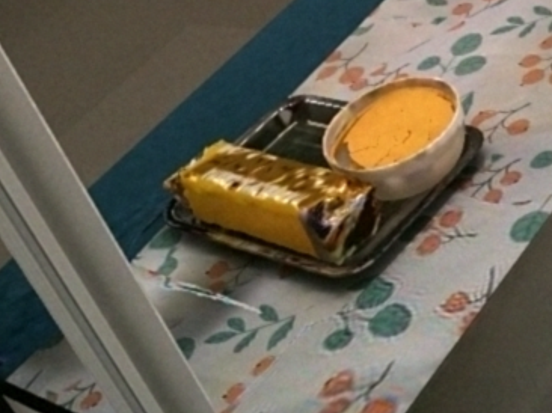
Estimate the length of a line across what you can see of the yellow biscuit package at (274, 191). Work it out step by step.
Physical size ≈ 6.8 cm
Opposite edges: (260, 237), (285, 158)
Apparent size = sqrt((285 - 260)^2 + (237 - 158)^2) = 83 px
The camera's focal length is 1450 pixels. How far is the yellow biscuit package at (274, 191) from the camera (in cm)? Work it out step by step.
Depth = focal length * physical size / apparent size = 1450 * 6.8 / 83 = 118.8 cm
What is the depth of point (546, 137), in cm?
118.2
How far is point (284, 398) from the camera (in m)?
1.027
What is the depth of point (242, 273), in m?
1.171
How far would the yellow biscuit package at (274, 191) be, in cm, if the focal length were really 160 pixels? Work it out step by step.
Depth = focal length * physical size / apparent size = 160 * 6.8 / 83 = 13.1 cm
